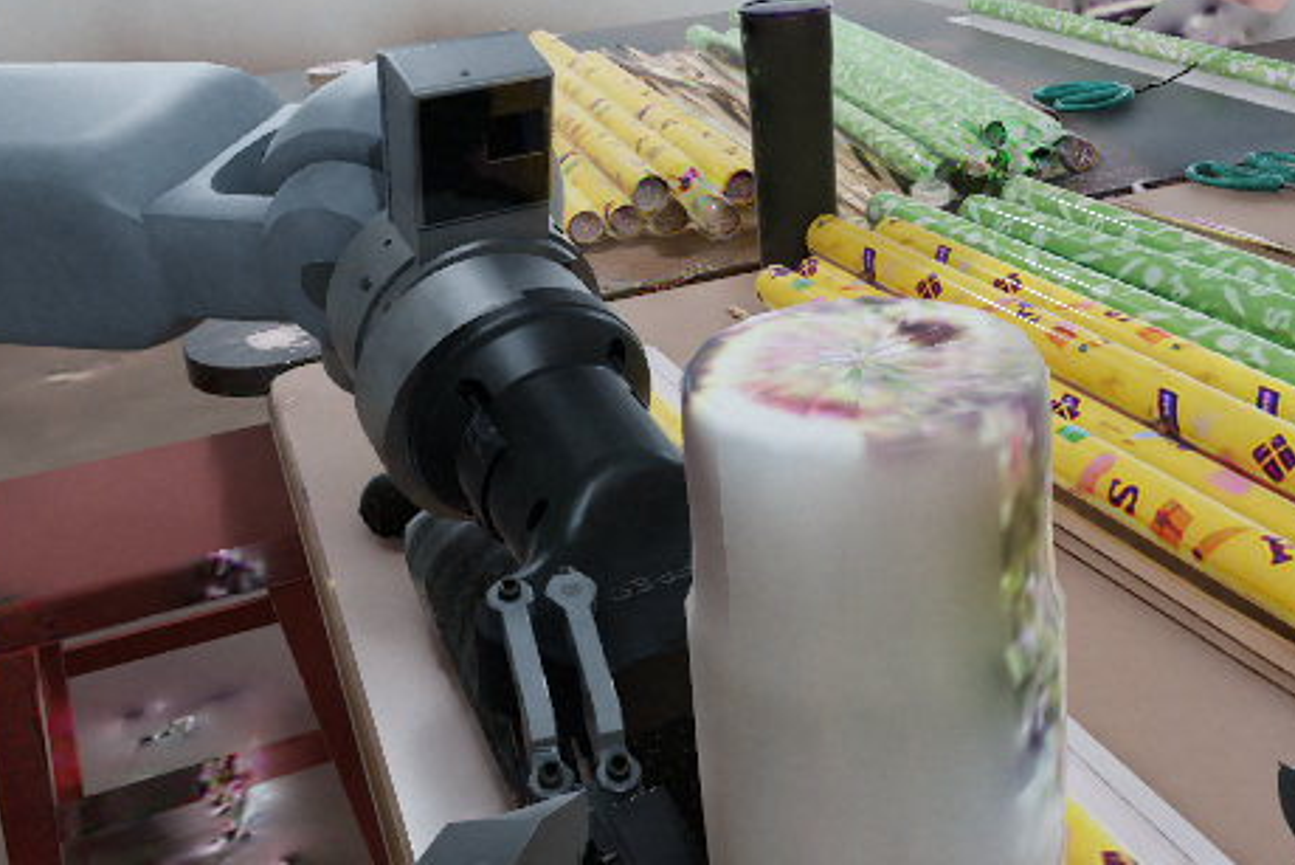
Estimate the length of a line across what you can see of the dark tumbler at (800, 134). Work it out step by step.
Real span ≈ 5.3 cm
Opposite edges: (751, 136), (832, 133)
Span in pixels = √((832 − 751)² + (136 − 133)²) = 81 px
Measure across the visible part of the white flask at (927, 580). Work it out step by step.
Real span ≈ 6.0 cm
Opposite edges: (689, 587), (1057, 577)
Span in pixels = √((1057 − 689)² + (587 − 577)²) = 368 px
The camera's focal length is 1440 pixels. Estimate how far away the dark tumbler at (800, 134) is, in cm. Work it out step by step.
Depth = focal length × real span ÷ span in pixels = 1440 × 5.3 ÷ 81 = 94.2 cm
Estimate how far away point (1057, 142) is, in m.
1.184
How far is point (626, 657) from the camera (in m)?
0.309
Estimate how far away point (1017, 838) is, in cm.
23.9
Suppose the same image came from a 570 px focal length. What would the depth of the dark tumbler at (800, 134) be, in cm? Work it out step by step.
Depth = focal length × real span ÷ span in pixels = 570 × 5.3 ÷ 81 = 37.3 cm
